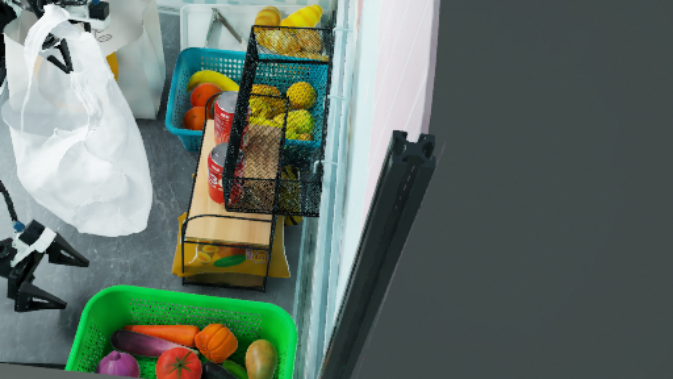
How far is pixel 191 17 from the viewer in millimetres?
1912

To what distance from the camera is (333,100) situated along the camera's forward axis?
1215 mm

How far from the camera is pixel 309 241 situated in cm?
158.8

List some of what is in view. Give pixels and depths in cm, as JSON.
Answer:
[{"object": "white plastic grocery bag", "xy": [69, 150], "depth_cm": 129.3}, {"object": "black wire mesh basket", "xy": [249, 73], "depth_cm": 131.4}, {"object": "black wire shelf", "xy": [246, 230], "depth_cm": 135.3}]

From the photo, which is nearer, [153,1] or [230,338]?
[230,338]

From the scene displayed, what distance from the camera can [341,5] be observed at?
1365 mm

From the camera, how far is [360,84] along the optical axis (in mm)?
1177

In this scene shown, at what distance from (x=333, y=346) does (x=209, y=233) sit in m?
0.639

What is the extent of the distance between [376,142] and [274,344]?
659 mm

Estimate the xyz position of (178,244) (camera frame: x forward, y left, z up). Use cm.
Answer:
(145.6, 30.9, -10.6)

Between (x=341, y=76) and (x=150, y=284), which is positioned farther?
(x=150, y=284)

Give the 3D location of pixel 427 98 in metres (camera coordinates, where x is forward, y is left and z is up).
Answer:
(0.578, -0.071, 0.071)

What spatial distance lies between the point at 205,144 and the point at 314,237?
309 millimetres

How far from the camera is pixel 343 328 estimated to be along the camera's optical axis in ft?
2.329

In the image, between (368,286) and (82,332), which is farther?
(82,332)

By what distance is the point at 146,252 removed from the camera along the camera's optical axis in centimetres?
149.2

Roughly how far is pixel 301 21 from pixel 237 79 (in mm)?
267

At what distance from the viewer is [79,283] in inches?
56.38
